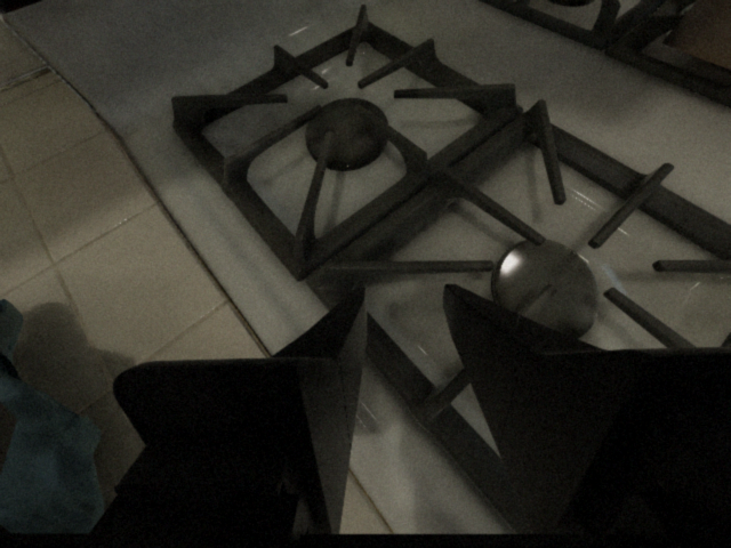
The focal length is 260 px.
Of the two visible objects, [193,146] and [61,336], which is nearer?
[61,336]

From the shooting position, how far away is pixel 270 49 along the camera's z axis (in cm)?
30.5

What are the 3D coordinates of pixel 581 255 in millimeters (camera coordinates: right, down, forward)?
(169, -15, 203)

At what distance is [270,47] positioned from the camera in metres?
0.305

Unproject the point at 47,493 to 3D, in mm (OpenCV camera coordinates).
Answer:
(-123, 85, 101)

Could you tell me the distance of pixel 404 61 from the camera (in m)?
0.250

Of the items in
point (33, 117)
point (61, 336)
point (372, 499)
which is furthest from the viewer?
point (33, 117)

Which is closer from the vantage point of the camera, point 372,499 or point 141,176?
point 372,499

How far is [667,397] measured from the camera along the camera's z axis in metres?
0.037

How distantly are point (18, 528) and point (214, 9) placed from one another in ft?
1.298

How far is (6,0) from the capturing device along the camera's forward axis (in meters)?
0.196

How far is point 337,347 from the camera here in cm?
6.2

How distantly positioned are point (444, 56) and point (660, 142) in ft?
0.737

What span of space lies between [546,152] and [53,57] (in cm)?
40.9

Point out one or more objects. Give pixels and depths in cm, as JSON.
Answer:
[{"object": "stove burner grate", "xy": [536, 126], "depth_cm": 21.4}]

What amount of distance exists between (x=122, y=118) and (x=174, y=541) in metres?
0.371

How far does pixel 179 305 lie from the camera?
179mm

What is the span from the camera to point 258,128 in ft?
0.923
